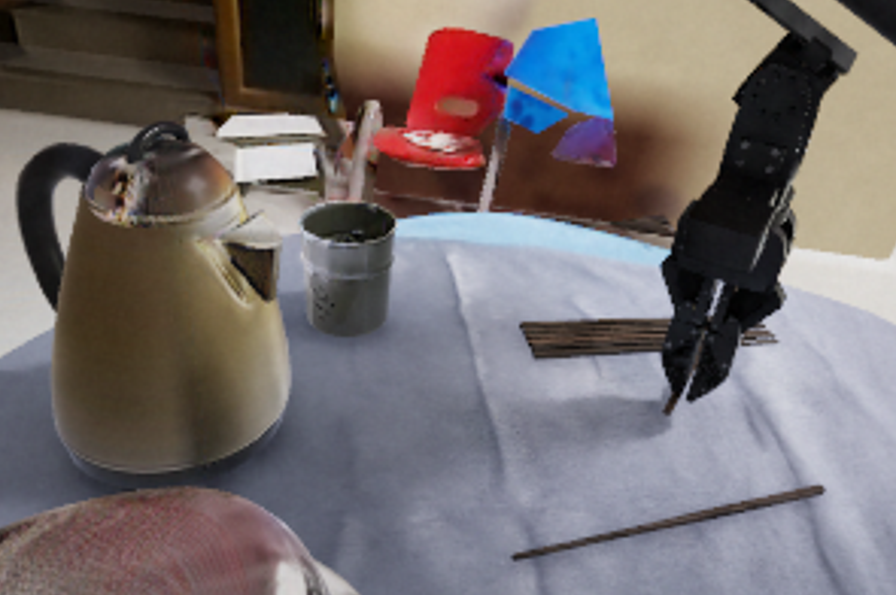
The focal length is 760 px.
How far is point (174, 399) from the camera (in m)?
0.480
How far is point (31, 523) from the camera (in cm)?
30.7
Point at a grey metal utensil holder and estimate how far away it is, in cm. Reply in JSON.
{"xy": [359, 268], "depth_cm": 65.0}
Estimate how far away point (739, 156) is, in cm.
47.7
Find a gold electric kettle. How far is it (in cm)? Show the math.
Location: (162, 399)
Edge pixels: (55, 326), (275, 284)
Apparent span = √((275 − 55)² + (326 − 284)²) = 224 px
Real span ≈ 14.1 cm
Distance from the camera = focal length × real span ÷ apparent span = 760 × 14.1 ÷ 224 = 47.8 cm
